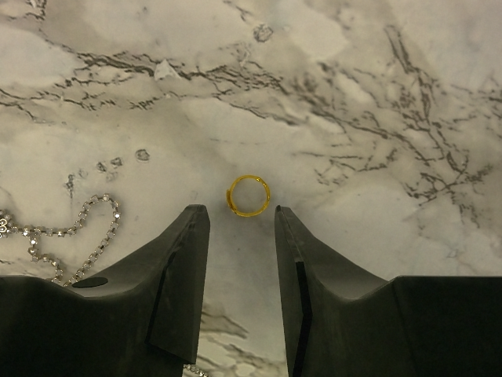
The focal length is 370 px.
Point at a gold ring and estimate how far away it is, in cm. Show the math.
Location: (266, 187)
Edge pixels: (232, 210), (264, 182)
Size in pixels = √((264 − 232)² + (210 − 182)²) = 43 px
Actual size ≈ 2.0 cm
Distance = focal length × actual size ÷ size in pixels = 370 × 2.0 ÷ 43 = 17.2 cm
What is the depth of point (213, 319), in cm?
18.6
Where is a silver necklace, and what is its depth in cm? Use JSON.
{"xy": [60, 232], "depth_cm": 17.0}
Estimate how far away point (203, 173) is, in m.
0.167
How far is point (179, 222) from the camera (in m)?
0.124
